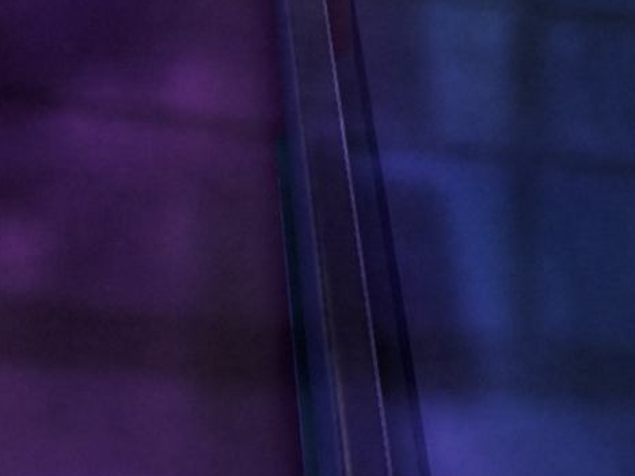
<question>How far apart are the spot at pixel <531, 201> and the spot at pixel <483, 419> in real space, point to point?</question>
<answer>about 1.5 in</answer>
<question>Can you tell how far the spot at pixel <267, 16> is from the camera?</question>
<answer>about 6.1 in</answer>
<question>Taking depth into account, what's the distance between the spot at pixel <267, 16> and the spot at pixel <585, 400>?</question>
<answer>about 3.1 in</answer>
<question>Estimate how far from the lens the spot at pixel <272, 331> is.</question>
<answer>about 5.1 in</answer>
